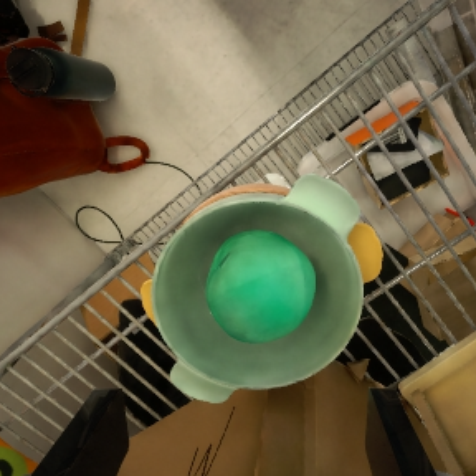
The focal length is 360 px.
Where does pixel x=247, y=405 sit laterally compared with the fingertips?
left by 1.4 centimeters

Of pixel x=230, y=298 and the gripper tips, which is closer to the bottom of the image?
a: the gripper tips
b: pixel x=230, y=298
a

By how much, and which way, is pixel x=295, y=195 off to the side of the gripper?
right by 1.8 centimeters

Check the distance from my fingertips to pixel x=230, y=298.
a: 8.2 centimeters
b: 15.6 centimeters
a

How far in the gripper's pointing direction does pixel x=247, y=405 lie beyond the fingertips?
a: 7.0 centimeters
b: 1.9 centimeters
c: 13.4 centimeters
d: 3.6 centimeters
c

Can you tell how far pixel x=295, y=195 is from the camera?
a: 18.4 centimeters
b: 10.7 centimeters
a

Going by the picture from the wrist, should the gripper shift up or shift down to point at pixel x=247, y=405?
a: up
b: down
b

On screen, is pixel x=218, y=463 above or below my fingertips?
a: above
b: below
b

